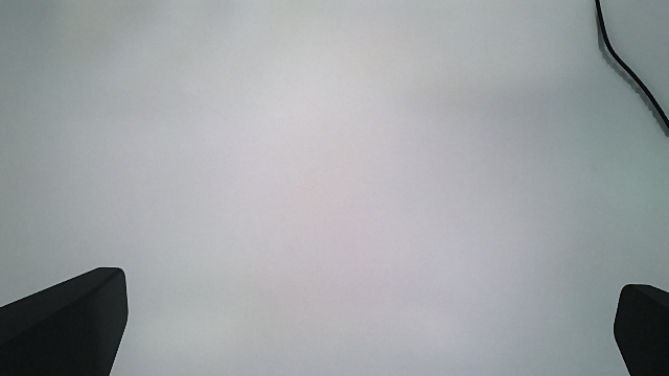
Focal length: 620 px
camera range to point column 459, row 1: 463mm
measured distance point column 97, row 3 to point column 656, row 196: 399mm
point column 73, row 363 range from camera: 89mm
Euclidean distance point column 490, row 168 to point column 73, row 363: 352mm
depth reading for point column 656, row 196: 415mm
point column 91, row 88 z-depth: 399mm
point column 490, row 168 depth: 409mm
